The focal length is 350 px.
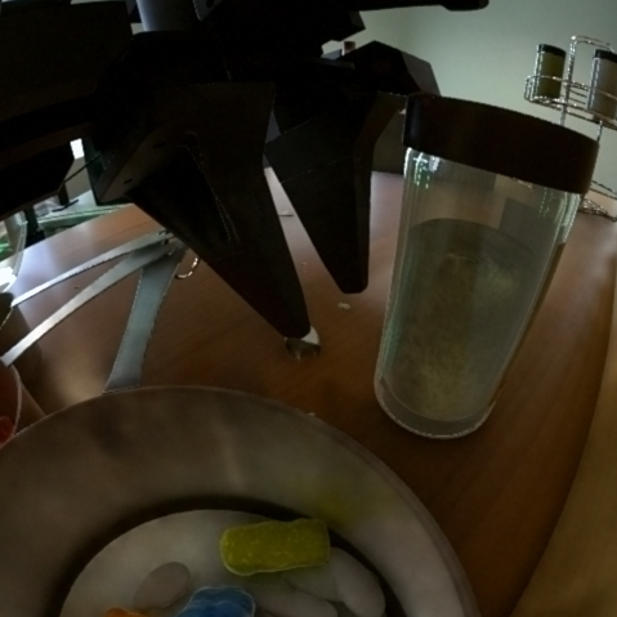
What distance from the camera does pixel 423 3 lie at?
0.232 ft

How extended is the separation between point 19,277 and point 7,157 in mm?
209

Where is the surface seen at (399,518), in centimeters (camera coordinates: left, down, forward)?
(-1.2, 2.8, 4.0)

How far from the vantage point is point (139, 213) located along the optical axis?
0.281 meters

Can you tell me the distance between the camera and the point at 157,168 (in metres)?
0.086

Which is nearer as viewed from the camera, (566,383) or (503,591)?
(503,591)

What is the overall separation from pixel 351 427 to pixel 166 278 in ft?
0.245

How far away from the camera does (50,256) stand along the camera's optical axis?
21.9 cm

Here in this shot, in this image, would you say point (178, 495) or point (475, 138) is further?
point (178, 495)

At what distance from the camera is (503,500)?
2.90 inches

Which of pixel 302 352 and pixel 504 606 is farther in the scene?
pixel 302 352

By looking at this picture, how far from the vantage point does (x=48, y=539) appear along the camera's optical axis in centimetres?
5.0

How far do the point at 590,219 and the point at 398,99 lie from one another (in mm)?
406

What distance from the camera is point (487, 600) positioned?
2.03 inches

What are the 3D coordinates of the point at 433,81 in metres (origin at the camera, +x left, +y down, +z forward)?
(-0.055, -0.108, 0.131)

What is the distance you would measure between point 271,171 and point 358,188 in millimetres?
301

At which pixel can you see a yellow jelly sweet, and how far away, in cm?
(277,541), 6.0 cm

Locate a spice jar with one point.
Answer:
[478,271]

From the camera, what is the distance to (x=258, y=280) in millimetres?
98
